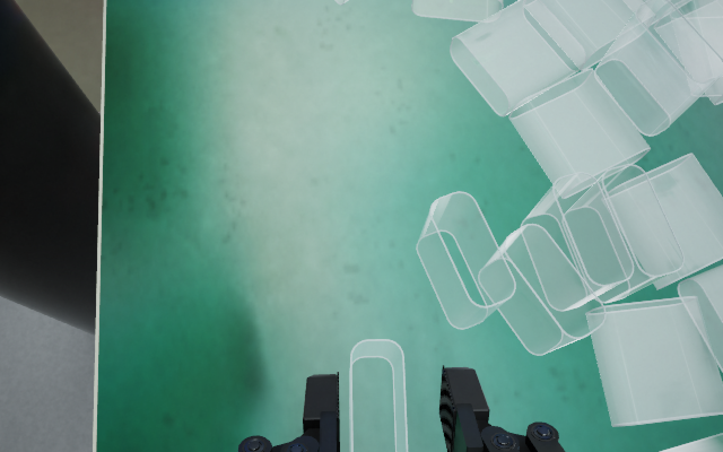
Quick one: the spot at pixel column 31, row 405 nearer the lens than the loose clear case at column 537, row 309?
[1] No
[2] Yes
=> [1] No
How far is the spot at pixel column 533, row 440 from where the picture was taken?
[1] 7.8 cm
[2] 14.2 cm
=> [2] 14.2 cm
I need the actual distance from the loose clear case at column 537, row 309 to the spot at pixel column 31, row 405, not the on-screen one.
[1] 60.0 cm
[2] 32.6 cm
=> [1] 60.0 cm
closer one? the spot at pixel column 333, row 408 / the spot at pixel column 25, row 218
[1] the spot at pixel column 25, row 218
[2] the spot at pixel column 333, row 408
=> [2] the spot at pixel column 333, row 408
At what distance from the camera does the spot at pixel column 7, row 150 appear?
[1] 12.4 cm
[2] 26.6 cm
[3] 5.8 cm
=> [2] 26.6 cm
